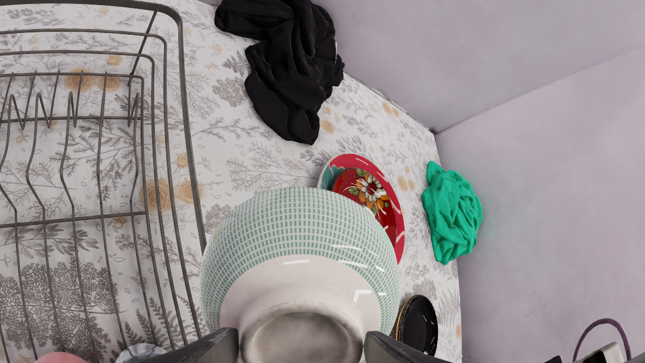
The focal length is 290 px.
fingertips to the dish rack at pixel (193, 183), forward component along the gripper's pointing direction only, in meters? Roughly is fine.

0.12 meters along the approach axis.

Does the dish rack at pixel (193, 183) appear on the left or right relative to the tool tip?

Pretty sure it's left.

